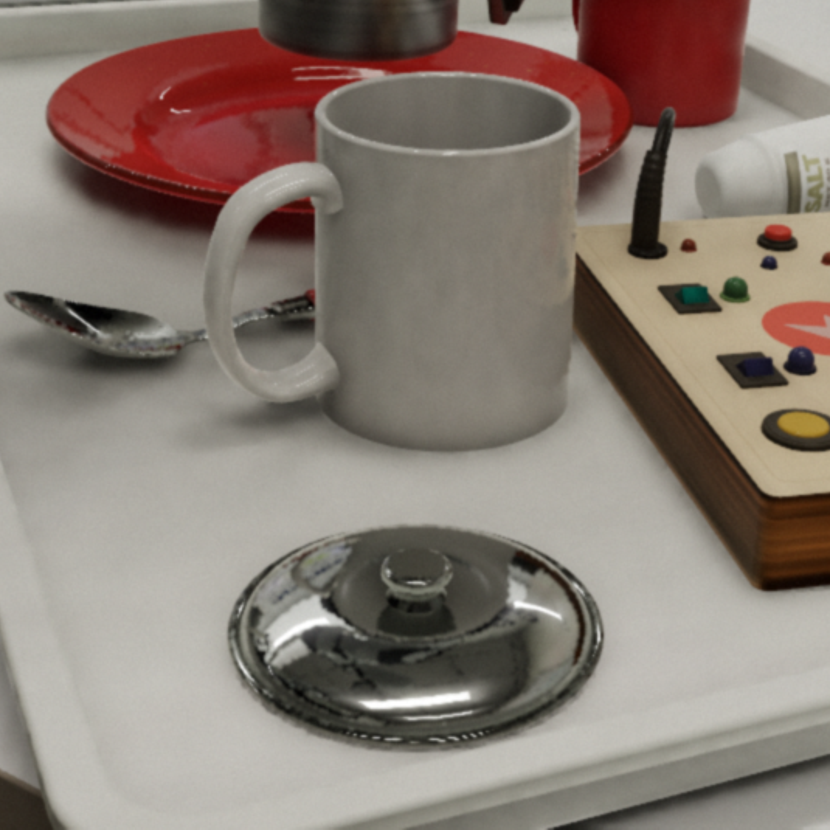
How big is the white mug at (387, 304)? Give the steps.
Actual span: about 11.9 cm
Edges: (382, 443), (396, 74)
Span in pixels = sqrt((396 - 382)^2 + (443 - 74)^2) = 369 px
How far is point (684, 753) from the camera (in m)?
0.367
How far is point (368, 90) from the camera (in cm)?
56.2
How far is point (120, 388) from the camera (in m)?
0.568
